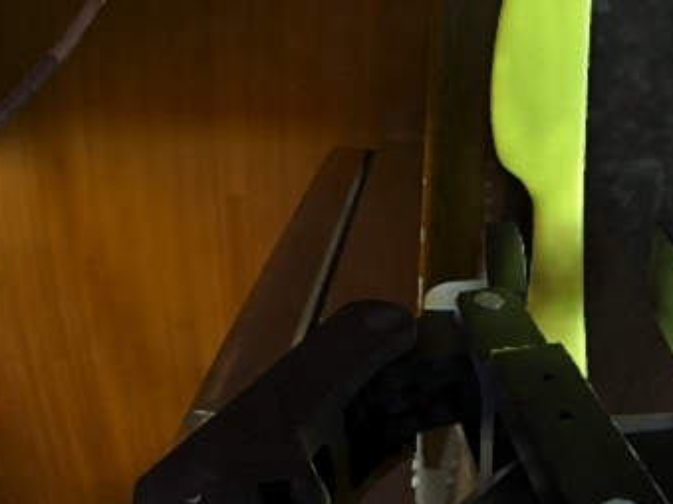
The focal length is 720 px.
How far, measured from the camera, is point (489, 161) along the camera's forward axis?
167mm

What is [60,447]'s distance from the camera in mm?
1482

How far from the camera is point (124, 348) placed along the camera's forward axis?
1.34 m

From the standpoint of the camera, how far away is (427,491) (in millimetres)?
219

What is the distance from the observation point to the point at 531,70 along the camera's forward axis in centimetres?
15.3

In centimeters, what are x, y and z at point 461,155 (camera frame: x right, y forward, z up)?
(3.0, 17.0, 2.3)

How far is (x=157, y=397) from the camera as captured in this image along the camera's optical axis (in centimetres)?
137.7

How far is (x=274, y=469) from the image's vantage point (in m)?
0.09

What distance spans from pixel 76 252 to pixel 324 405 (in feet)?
4.16

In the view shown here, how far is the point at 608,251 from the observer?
17.2 cm

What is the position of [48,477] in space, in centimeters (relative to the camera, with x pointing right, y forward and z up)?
(-66.9, 153.0, -52.2)

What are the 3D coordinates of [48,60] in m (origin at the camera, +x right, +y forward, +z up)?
(-0.104, 0.238, 0.064)

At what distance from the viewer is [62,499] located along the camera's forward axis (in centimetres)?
155.3
